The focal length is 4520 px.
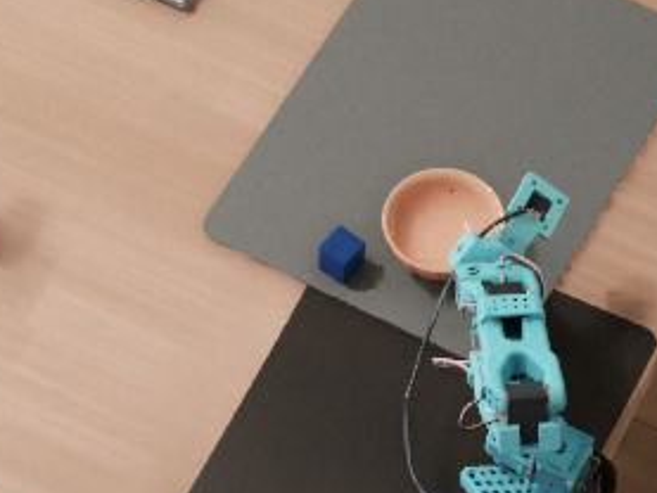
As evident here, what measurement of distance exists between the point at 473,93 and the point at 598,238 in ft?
0.585

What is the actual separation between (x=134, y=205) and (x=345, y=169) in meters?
0.184

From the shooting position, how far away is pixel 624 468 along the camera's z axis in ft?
15.083

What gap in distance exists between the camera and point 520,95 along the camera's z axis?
3.932 meters

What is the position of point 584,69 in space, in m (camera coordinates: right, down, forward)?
(0.224, -0.154, 3.948)

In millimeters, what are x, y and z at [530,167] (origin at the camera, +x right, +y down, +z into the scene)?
(174, -68, 3894)

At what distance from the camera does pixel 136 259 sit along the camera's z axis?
12.612 feet

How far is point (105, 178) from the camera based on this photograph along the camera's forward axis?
3885mm

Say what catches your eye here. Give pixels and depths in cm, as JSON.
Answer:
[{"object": "blue cube", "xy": [340, 252], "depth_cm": 380.3}]

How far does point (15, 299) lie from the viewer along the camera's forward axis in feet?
12.539

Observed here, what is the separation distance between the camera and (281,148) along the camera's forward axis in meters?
3.899

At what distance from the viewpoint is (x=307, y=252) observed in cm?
384.5

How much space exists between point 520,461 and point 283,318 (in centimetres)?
27.3

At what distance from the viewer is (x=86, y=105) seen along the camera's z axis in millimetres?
3923

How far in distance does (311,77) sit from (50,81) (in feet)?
0.745
